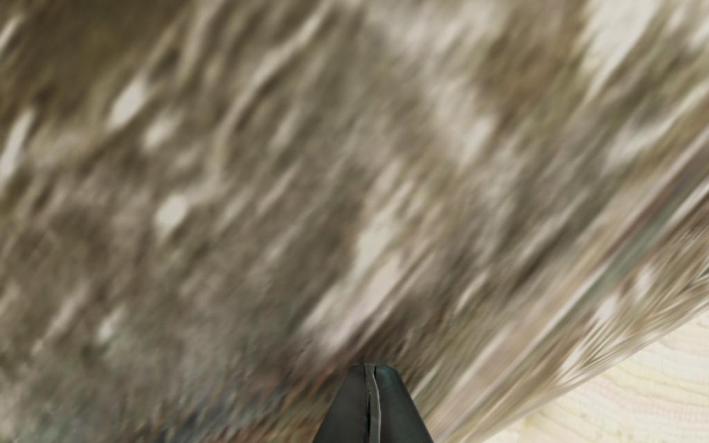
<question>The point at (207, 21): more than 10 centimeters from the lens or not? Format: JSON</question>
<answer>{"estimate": false}</answer>
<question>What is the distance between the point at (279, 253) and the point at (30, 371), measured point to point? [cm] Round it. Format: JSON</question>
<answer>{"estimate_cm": 4}</answer>
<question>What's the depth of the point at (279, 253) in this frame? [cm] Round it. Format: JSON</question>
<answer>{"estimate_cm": 9}</answer>
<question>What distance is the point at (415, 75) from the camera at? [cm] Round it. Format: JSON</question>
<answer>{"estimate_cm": 8}</answer>
